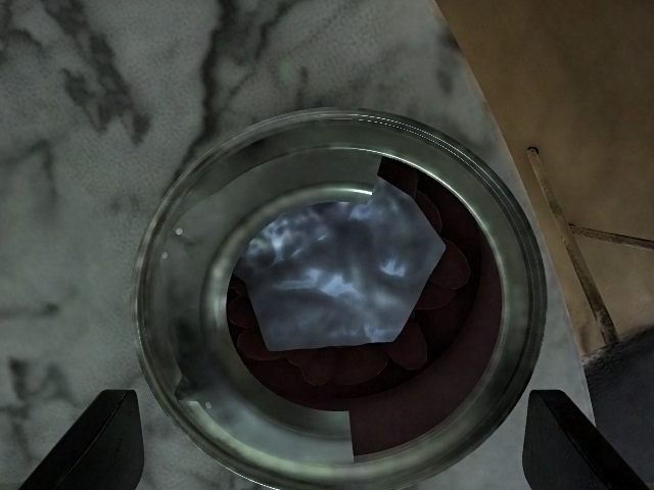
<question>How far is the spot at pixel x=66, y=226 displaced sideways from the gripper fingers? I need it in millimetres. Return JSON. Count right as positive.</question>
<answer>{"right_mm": -84}</answer>
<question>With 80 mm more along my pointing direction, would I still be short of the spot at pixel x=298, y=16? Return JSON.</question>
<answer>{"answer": false}</answer>
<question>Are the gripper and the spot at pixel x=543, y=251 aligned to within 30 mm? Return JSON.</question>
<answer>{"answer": false}</answer>
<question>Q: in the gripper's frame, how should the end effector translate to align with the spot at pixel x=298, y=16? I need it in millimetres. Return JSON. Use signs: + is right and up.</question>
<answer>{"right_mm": -9, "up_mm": 95}</answer>
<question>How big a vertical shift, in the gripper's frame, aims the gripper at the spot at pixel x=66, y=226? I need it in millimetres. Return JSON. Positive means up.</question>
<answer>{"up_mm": 33}</answer>
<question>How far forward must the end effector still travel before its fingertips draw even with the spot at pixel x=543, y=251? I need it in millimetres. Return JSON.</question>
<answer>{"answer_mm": 45}</answer>
